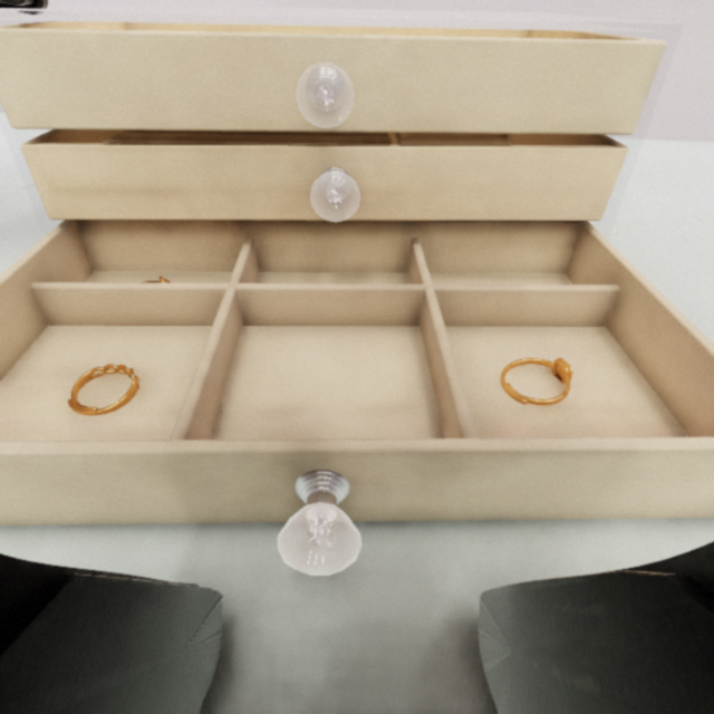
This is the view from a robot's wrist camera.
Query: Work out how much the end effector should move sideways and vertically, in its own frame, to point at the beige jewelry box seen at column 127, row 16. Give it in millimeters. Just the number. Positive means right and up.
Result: [-71, 135]
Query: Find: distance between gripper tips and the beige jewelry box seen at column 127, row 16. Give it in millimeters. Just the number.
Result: 176
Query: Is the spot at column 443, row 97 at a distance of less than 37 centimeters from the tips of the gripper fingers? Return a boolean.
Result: True
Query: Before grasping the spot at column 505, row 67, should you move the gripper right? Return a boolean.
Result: True
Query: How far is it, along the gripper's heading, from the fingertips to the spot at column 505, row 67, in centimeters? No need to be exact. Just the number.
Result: 10
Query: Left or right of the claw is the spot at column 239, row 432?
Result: left
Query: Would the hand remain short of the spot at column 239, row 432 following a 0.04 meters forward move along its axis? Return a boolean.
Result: True
